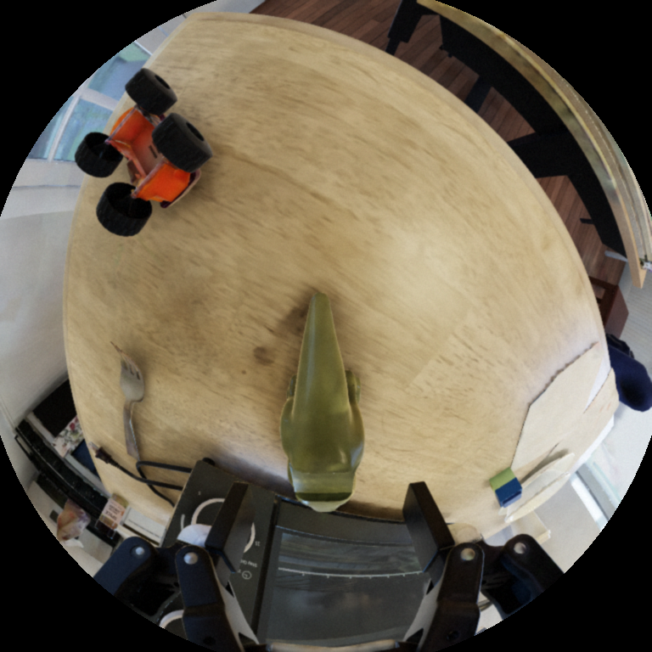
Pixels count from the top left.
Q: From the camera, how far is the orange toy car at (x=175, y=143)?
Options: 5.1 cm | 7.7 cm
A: 5.1 cm
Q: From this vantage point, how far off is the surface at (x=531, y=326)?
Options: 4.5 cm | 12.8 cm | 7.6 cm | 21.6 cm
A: 12.8 cm
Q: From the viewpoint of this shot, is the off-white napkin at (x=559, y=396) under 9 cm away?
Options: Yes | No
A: No
